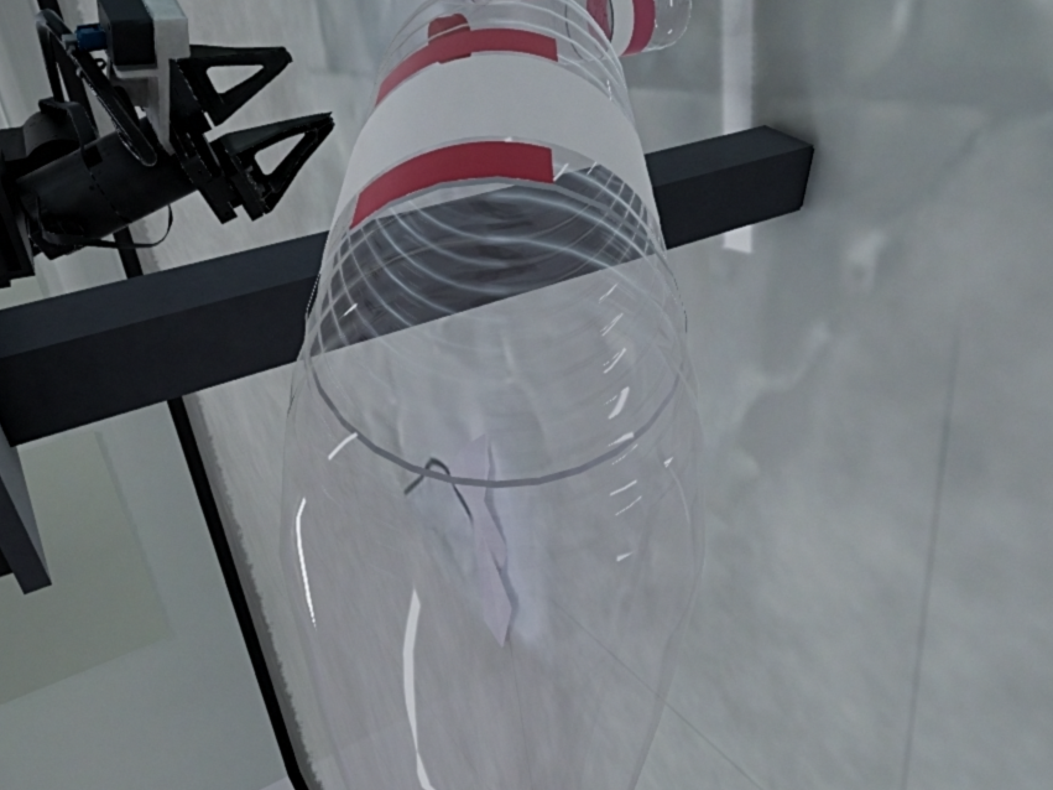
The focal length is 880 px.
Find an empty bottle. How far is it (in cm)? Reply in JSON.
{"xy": [504, 427], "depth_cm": 9.8}
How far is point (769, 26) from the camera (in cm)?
65.6
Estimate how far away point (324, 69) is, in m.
1.479
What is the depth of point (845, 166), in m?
0.637
